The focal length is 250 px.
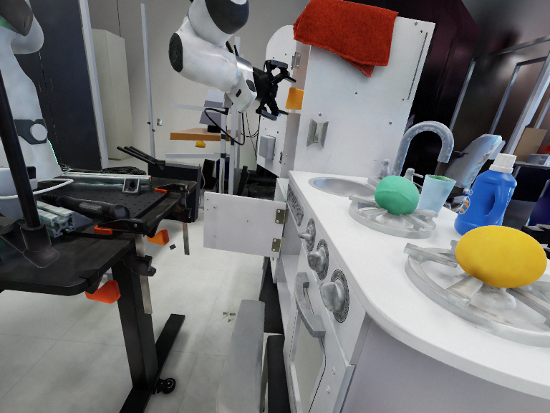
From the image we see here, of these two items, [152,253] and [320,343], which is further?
[152,253]

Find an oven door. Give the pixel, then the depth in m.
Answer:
(310,372), 0.402 m

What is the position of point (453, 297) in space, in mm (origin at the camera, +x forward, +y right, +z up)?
(204, 147, -75)

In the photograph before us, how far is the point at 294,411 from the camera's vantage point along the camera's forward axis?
1.462ft

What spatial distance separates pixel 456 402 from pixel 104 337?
1.324 metres

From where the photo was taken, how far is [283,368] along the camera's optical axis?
598 mm

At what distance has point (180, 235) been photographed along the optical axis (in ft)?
6.641

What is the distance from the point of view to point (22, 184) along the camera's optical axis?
27.1cm

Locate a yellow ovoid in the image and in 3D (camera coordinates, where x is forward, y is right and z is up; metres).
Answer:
(521,261), at (0.204, 0.204, -0.045)

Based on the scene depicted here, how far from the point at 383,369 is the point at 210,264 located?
5.138ft

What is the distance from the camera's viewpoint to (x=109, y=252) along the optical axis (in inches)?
18.71

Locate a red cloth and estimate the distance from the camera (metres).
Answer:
[368,24], 0.549 metres

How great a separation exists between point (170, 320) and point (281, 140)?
0.945 meters

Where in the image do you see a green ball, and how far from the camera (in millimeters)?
[398,199], 362 millimeters

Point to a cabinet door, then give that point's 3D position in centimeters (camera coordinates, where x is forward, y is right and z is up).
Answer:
[262, 221], at (72.7, -3.7, -4.3)

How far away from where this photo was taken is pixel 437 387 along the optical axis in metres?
0.282

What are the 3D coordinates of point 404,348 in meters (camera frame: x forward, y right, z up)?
(0.253, 0.133, -0.144)

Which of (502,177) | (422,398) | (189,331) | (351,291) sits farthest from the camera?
(189,331)

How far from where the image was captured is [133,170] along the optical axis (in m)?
0.867

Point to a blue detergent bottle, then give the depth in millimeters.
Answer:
[490,197], 339 millimeters

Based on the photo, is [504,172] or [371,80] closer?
[504,172]

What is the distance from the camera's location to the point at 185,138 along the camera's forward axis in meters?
2.395

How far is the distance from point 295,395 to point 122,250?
0.428 m
